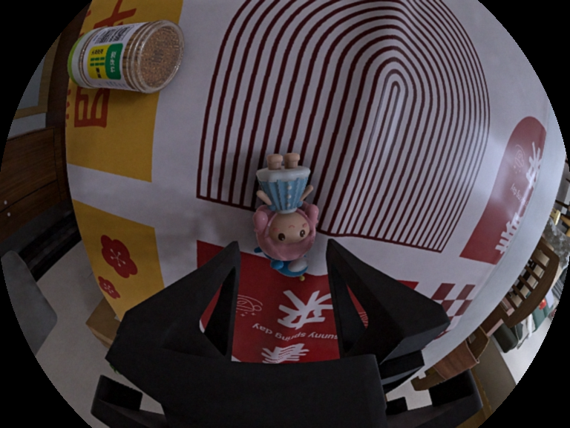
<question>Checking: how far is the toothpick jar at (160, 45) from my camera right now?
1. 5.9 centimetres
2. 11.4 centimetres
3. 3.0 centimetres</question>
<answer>1. 5.9 centimetres</answer>
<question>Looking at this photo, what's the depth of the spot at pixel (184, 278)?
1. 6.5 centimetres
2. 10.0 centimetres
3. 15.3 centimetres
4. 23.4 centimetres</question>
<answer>1. 6.5 centimetres</answer>
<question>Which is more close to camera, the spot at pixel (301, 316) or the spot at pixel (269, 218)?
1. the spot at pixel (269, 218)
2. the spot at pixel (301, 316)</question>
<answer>1. the spot at pixel (269, 218)</answer>
